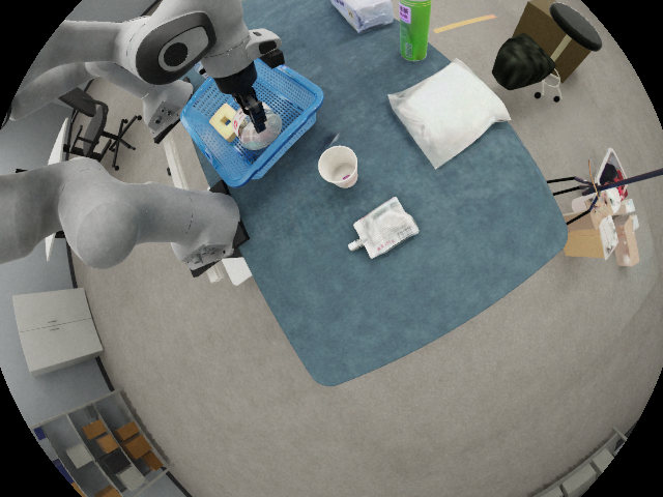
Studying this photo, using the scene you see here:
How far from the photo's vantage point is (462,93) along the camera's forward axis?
38.1cm

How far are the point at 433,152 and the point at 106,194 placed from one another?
0.545 metres

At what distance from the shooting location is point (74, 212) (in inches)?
6.33

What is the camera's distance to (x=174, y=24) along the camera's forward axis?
0.149 m

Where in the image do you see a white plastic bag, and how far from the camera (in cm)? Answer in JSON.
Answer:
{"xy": [442, 97], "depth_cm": 39.6}

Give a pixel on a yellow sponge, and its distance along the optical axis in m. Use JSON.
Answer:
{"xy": [220, 119], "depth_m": 0.537}

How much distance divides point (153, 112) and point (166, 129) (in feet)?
0.269

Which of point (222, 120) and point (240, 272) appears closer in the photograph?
point (222, 120)

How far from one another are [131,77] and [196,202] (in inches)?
18.11

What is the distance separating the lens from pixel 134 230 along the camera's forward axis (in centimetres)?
23.0

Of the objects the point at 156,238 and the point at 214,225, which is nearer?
the point at 156,238

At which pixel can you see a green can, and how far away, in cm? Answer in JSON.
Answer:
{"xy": [413, 51], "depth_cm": 40.7}

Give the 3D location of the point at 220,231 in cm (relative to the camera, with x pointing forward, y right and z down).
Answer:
(48.5, -24.0, -3.7)

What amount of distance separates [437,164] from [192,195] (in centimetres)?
49.2

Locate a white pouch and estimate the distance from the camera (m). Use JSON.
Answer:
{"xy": [383, 223], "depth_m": 0.446}

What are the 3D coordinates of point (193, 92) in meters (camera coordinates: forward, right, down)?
(0.597, -0.459, -0.518)

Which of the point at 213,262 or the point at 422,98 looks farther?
the point at 213,262

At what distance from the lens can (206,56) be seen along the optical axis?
0.240 m

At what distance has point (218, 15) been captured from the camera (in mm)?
180

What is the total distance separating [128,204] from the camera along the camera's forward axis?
0.220 metres

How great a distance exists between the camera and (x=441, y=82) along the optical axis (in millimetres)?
394

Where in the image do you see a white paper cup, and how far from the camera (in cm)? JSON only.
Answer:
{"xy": [341, 162], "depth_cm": 47.0}
